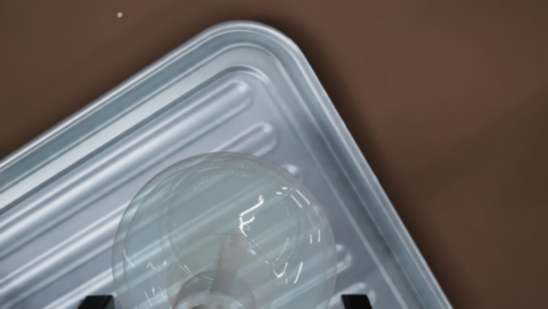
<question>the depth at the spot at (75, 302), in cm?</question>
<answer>approx. 24.4 cm</answer>
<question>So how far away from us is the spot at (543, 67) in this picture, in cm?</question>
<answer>approx. 22.9 cm</answer>
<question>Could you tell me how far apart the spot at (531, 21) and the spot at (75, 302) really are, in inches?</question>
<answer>approx. 8.8 in</answer>
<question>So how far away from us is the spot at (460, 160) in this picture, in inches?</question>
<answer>approx. 9.3 in</answer>
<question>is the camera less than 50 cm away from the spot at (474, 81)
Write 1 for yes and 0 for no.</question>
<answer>1</answer>
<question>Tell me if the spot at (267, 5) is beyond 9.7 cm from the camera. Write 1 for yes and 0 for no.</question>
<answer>1</answer>
